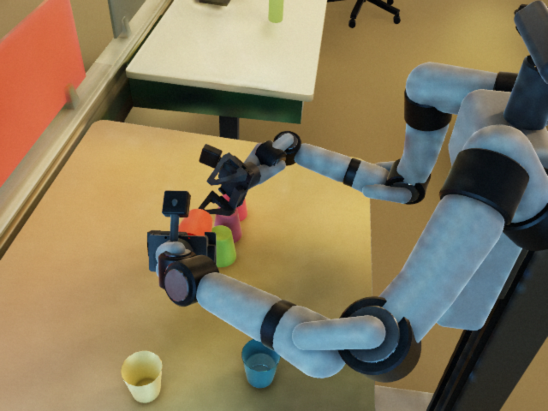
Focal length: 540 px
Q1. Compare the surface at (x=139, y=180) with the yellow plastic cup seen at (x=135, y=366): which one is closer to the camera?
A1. the yellow plastic cup seen at (x=135, y=366)

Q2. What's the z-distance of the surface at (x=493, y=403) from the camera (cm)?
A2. 121.2 centimetres

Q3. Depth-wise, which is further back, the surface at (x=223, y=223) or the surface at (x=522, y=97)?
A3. the surface at (x=223, y=223)

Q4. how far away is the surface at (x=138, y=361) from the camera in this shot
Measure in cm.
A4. 105.8 centimetres

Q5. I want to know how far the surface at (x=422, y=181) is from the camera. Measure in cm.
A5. 114.0 centimetres

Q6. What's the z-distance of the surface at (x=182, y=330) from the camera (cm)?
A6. 118.4 centimetres

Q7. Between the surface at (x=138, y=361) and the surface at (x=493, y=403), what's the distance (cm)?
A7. 78.2 centimetres

